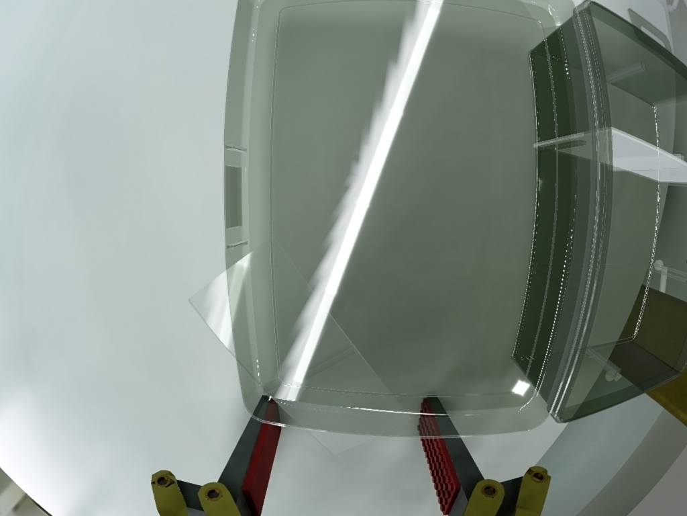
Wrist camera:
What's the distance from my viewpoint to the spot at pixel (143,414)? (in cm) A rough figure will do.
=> roughly 14 cm
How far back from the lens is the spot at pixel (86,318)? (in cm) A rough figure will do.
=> roughly 13 cm
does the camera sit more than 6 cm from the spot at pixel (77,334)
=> yep
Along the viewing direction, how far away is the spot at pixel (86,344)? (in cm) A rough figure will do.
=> roughly 13 cm
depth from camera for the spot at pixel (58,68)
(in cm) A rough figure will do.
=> roughly 10 cm
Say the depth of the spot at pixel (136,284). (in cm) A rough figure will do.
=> roughly 12 cm
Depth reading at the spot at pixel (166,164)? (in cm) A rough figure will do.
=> roughly 11 cm
